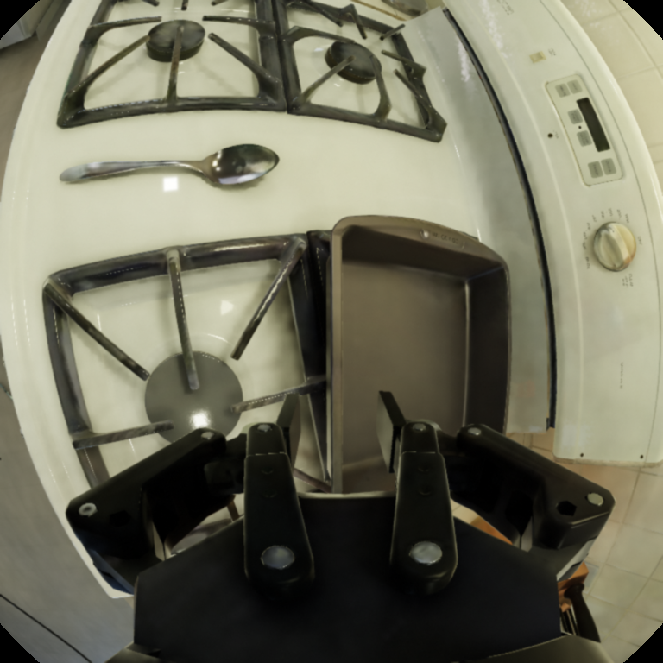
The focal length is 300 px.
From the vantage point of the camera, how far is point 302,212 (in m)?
0.26

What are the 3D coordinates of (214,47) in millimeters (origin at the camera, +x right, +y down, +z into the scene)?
(-142, -344, 235)

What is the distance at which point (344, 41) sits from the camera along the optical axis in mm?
256

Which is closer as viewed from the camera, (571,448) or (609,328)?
(609,328)

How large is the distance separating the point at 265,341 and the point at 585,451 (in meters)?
0.40

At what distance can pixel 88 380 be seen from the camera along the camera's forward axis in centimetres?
18.8

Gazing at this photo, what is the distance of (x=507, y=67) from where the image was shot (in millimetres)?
235

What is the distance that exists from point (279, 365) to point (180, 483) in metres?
0.20

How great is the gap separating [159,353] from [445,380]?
27.8 cm

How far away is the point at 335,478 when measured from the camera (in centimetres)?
18.9

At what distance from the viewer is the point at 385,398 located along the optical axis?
0.13 metres

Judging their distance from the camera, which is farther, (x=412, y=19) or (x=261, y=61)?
(x=412, y=19)

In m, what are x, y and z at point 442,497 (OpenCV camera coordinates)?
(0.023, 0.035, 0.055)

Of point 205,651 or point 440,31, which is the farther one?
point 440,31

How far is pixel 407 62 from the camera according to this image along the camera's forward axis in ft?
1.00

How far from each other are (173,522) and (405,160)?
392 millimetres

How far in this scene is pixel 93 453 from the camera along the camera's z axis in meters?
0.18

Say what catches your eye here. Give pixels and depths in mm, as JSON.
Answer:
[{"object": "utensil", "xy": [224, 164], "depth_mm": 226}, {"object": "oven temperature dial", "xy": [617, 244], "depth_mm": 198}, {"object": "burner grate", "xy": [53, 310], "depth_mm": 162}]
